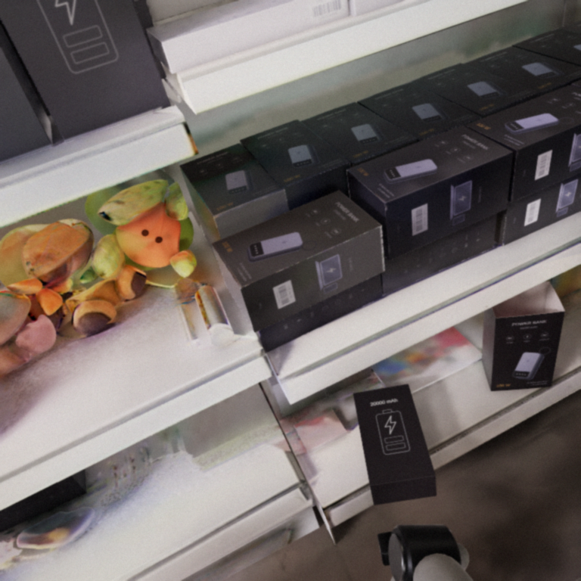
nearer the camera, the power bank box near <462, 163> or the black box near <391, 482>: power bank box
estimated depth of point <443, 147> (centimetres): 66
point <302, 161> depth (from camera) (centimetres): 70
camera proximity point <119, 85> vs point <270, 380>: point <119, 85>
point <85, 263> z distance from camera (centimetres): 71
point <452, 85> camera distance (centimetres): 80
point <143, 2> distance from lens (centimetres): 49
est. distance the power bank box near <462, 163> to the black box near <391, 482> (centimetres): 46
